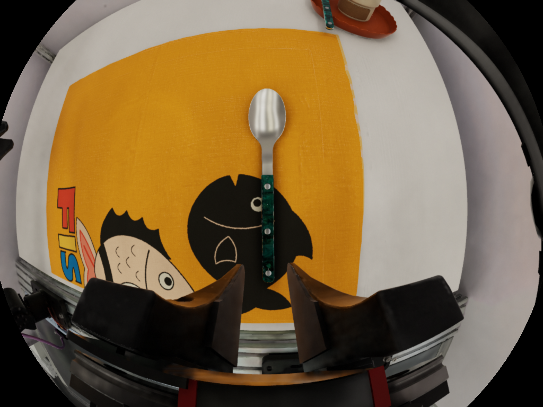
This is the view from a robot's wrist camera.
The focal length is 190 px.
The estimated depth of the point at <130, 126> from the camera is 209mm.
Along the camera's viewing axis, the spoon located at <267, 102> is 198mm out.
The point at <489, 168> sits 192mm from the camera.
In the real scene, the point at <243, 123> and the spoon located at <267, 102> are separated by 36mm, point to point.
